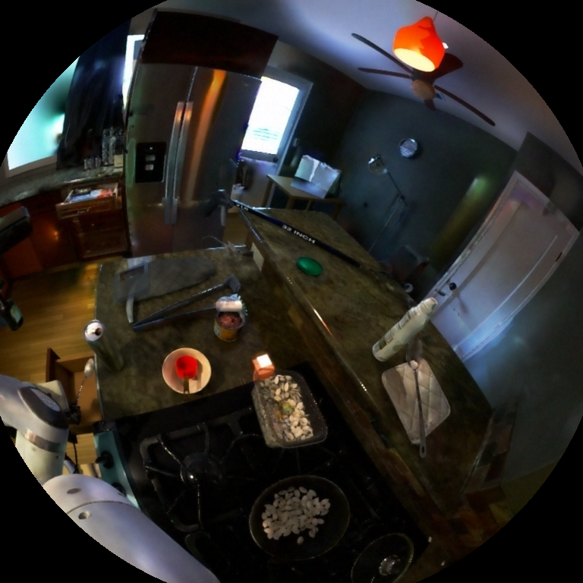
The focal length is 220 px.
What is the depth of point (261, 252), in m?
0.82
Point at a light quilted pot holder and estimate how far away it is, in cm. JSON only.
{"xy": [408, 411], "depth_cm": 39.8}
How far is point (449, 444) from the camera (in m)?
0.36
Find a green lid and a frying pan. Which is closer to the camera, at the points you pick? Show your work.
Green lid: pixel (315, 270), depth ≈ 66.6 cm
Frying pan: pixel (341, 517), depth ≈ 26.6 cm
Comparison: 26.6 < 66.6
Closer to the camera: frying pan
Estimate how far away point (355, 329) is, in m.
0.55
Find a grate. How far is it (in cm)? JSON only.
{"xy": [261, 476], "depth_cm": 32.9}
